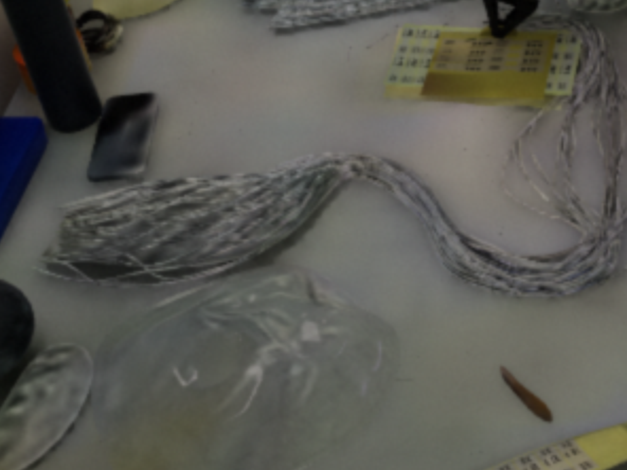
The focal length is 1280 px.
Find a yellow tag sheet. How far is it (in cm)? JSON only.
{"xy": [507, 75], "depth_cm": 149.1}
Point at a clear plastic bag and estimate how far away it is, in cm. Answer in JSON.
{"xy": [246, 390], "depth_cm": 113.8}
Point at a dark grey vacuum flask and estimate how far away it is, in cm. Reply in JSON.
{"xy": [68, 79], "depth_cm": 146.7}
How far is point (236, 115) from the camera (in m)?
1.504
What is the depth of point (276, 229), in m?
1.313
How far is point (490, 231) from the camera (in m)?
1.311
